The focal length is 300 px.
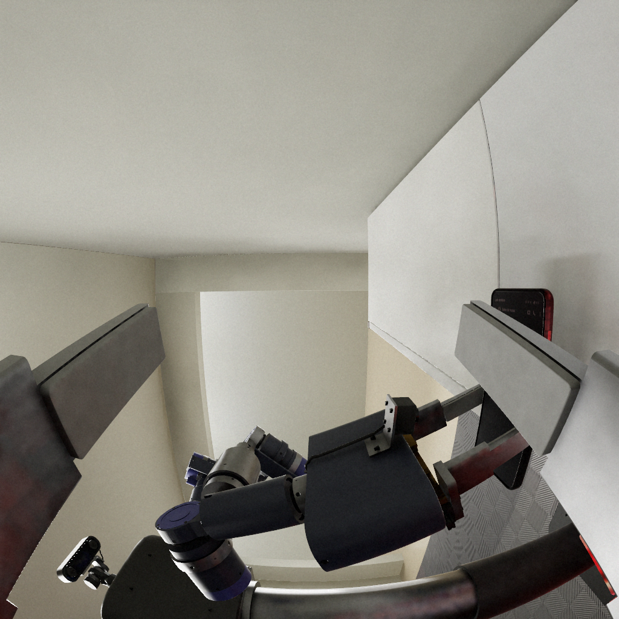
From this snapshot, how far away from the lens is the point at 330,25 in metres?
0.211

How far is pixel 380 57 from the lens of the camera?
10.22 inches

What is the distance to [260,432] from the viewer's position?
560mm

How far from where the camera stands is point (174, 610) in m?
0.310

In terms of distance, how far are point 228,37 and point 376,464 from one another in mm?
420

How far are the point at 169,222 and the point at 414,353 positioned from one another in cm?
109.9

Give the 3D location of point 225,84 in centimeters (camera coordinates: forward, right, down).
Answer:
(31.1, -10.9, -29.4)

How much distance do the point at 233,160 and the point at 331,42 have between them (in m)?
0.394

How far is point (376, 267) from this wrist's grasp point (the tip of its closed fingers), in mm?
947

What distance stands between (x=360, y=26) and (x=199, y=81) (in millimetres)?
211

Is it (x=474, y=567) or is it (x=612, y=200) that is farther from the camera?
(x=474, y=567)

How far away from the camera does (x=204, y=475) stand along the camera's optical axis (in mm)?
763

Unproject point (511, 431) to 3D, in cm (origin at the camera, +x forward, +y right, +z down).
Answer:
(17.4, 14.5, 8.8)

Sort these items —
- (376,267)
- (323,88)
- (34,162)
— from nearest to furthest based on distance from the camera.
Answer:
(323,88), (34,162), (376,267)

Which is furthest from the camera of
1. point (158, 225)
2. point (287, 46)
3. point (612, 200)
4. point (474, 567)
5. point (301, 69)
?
point (158, 225)

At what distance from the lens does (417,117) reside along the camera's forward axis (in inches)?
15.48

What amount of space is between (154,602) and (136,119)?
83.4 cm

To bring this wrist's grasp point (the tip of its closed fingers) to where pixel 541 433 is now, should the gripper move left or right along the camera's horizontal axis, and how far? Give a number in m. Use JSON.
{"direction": "right", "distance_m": 0.046}

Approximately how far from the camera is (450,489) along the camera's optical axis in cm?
14.8

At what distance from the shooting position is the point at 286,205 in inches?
39.77

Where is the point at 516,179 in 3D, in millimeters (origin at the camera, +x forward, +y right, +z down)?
(253, 222, -139)

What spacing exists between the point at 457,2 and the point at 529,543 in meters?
0.959

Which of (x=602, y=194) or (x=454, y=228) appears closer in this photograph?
(x=602, y=194)

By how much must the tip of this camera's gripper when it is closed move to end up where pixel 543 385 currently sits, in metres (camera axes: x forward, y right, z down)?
(-0.041, 0.046, 0.008)

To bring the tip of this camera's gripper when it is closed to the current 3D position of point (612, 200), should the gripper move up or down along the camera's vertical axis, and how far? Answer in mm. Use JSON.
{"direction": "up", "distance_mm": 86}

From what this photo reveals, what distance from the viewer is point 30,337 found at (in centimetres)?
120.0

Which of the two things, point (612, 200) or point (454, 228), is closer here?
point (612, 200)
